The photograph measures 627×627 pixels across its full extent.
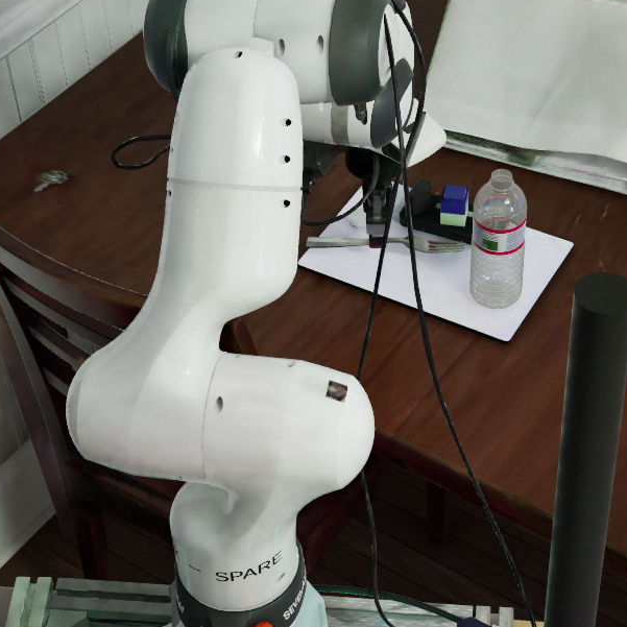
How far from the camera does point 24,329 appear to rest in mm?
2031

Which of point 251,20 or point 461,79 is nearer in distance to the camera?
point 251,20

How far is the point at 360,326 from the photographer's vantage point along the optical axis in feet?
6.321

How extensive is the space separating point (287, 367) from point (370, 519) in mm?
347

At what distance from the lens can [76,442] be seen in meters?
1.274

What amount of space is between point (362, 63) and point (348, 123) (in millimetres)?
406

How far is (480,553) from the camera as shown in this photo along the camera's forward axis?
2603mm

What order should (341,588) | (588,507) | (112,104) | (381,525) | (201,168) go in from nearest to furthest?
(588,507), (201,168), (341,588), (112,104), (381,525)

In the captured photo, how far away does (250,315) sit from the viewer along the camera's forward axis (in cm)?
194.8

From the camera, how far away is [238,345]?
170.3 cm

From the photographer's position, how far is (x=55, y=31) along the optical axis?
2.247m

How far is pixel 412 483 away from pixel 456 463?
957mm

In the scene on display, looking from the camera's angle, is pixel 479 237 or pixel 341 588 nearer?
pixel 341 588

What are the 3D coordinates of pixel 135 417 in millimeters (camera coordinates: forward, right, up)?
(1243, -142, -83)

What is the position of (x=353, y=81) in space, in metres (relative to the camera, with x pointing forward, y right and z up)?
(1.278, 0.033, 0.190)

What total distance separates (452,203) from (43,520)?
106.9 centimetres

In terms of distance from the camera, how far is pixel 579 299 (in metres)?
0.840
